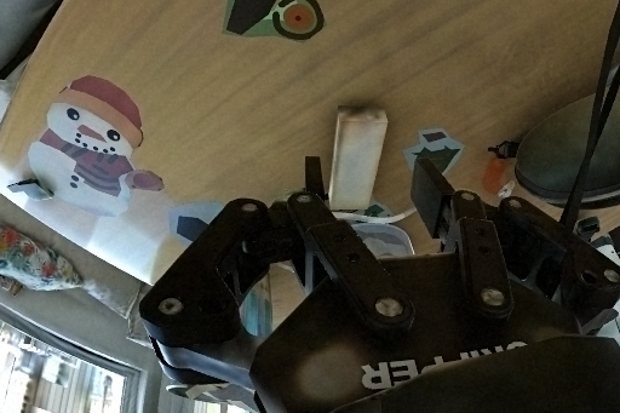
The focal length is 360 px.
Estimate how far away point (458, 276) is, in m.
0.09
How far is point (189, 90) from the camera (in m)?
0.19
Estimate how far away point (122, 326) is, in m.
1.48
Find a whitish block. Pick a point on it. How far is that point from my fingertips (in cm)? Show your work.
Where the fingertips would meet: at (366, 174), depth ≈ 16.9 cm
Whitish block: at (346, 188), depth ≈ 22.2 cm
Forward = object depth − fingertip depth = 22.2 − 16.9 = 5.3 cm
Right of the fingertips ≈ -0.3 cm
Down from the fingertips ≈ 1.1 cm
Distance = √(forward² + right² + down²) = √(5.3² + (-0.3)² + 1.1²) = 5.4 cm
